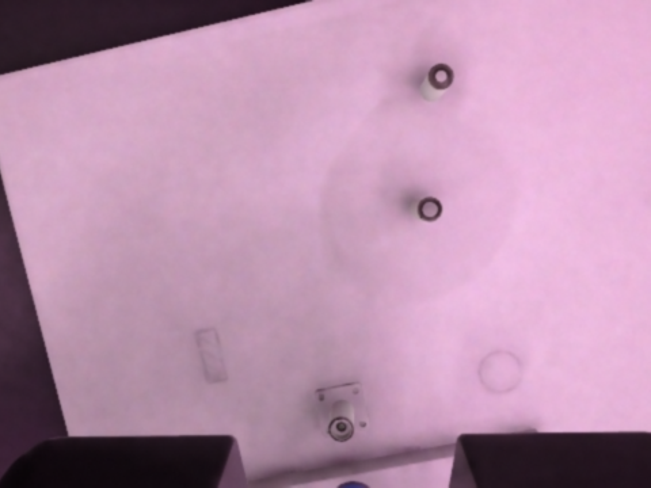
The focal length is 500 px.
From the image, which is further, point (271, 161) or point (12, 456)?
point (12, 456)

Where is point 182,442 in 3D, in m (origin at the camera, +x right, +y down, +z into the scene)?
(-0.013, 0.018, 0.045)

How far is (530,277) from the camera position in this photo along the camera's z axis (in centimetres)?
17.2

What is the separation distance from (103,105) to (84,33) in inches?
1.17

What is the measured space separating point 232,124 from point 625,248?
0.464 ft

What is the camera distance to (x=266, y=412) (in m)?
0.18

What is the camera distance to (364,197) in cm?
17.3

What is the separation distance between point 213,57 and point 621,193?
0.15 m

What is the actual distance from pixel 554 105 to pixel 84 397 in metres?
0.20

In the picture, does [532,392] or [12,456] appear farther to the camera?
[12,456]

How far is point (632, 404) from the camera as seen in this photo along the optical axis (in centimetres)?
17.4

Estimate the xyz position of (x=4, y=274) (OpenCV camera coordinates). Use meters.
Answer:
(-0.121, 0.011, 0.190)

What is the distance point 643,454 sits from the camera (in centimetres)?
4.1

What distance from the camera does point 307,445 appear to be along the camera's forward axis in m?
0.18

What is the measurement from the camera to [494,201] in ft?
0.56

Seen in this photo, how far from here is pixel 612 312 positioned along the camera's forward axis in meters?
0.17

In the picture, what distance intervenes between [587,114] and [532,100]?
19 mm

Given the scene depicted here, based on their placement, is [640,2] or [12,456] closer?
[640,2]

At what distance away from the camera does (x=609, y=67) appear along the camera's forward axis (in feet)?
0.54

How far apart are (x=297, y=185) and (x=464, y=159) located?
58 mm

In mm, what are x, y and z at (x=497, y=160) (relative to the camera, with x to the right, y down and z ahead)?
(58, -28, 170)
